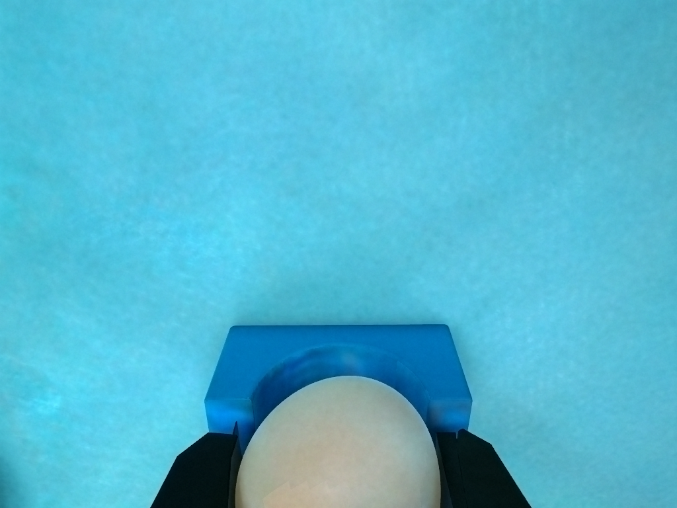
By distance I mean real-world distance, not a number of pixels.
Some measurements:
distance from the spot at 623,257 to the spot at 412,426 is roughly 74 millimetres
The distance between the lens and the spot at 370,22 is 102 millimetres.
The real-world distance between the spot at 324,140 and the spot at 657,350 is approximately 109 millimetres.
